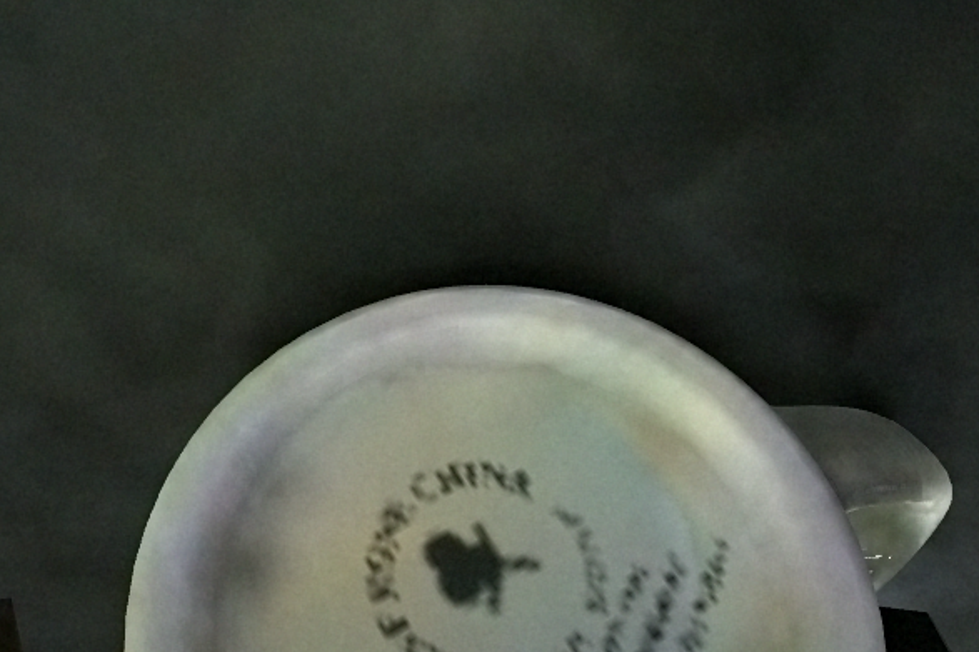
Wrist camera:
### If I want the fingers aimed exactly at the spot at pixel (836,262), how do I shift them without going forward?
Right by 1.9 inches, up by 1.2 inches

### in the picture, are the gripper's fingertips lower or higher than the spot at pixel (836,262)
Lower

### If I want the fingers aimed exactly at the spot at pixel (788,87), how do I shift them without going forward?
Right by 1.4 inches, up by 2.2 inches

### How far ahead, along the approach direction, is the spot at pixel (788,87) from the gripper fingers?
0.4 inches

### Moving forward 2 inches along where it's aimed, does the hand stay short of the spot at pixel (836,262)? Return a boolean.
False

